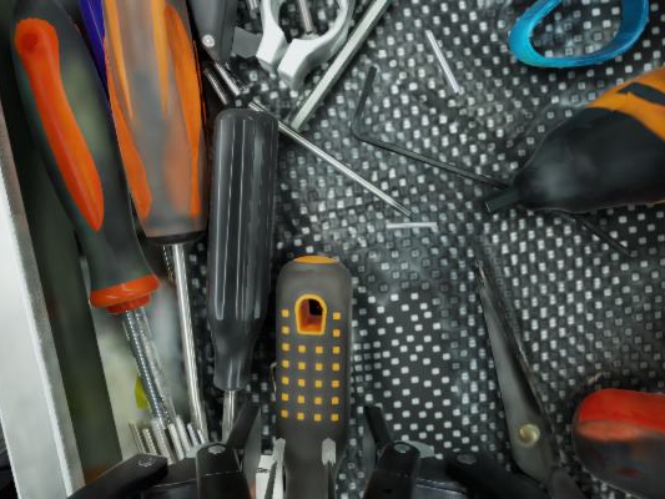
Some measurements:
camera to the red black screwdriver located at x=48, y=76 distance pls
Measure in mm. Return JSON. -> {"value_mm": 168}
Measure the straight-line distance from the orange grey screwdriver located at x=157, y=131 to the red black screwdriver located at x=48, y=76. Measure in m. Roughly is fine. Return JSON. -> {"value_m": 0.04}
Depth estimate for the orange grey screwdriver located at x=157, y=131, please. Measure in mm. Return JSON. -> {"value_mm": 166}
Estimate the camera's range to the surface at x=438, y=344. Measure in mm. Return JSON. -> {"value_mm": 204}
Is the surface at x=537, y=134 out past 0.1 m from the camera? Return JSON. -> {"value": true}
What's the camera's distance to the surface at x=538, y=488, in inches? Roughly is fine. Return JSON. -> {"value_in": 8}
